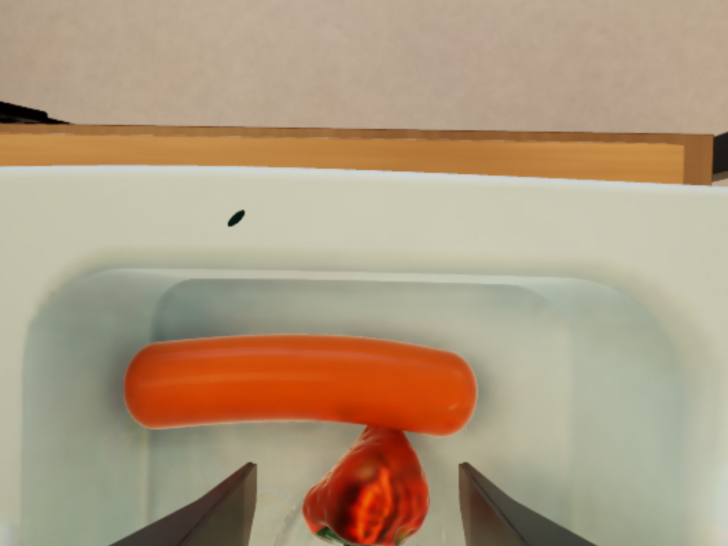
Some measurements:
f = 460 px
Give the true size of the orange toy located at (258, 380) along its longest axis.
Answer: 0.106 m
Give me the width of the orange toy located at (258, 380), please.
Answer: 0.027 m
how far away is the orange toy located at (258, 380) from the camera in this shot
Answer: 0.136 m
